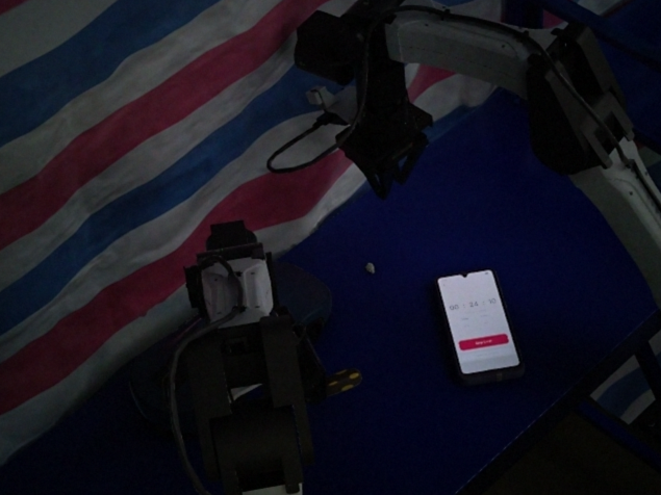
(1) Of the spot at pixel (363, 31) and the spot at pixel (542, 184), which sits deeper in the scene?
Solution: The spot at pixel (542, 184).
(2) Report the depth value at the smartphone at pixel (479, 308). Roughly is fine.
Solution: About 1.7 meters from the camera.
(3) Guess how far the spot at pixel (514, 113) is from the lens. Roughly is fine.
Solution: Somewhere near 2.0 meters.
(4) Not the pixel distance, the real one: how far is the spot at pixel (600, 83) from the smartphone at pixel (479, 308)? Roughly is fine.
Solution: I get 0.4 meters.
